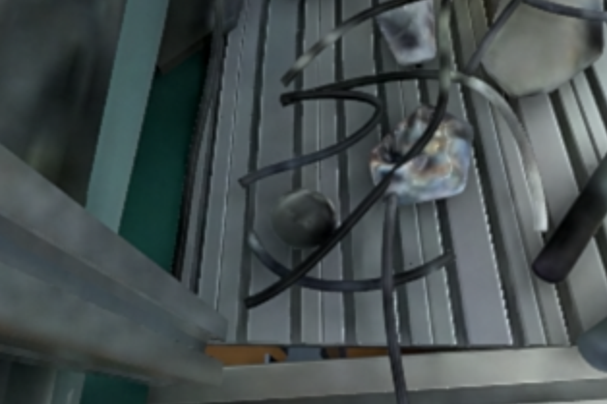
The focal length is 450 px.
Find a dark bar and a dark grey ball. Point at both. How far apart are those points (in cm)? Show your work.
Dark bar: pixel (602, 196), depth ~ 22.5 cm
Dark grey ball: pixel (298, 223), depth ~ 21.3 cm
Gap in the image plane ~ 15.1 cm
Depth gap = 22.5 - 21.3 = 1.2 cm
Straight-line distance = sqrt(gap in the image plane**2 + depth gap**2) = sqrt(15.1**2 + 1.2**2) = 15.1 cm
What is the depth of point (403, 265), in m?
0.238
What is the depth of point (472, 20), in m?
0.308
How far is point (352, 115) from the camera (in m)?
0.275
